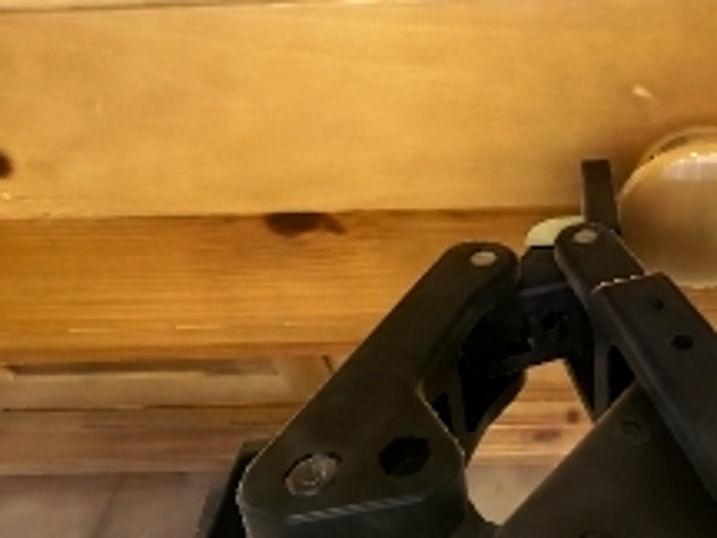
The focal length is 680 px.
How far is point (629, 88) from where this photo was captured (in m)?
0.136

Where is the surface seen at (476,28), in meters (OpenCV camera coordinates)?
(0.025, -0.051, 0.136)

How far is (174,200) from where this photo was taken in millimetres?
198

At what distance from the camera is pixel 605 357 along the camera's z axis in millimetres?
98

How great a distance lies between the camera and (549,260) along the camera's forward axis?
123 millimetres

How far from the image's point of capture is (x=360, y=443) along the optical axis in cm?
8.7

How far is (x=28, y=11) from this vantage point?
164 mm

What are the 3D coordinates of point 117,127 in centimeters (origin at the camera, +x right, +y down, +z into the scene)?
(-5.1, -3.6, 18.3)

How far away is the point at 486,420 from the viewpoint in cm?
11.9

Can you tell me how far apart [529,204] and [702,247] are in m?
0.047

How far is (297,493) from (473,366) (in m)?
0.050

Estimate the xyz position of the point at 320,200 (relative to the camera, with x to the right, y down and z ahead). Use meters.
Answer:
(-0.006, -0.019, 0.186)

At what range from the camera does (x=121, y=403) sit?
2.890 feet

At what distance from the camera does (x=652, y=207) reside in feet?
0.448
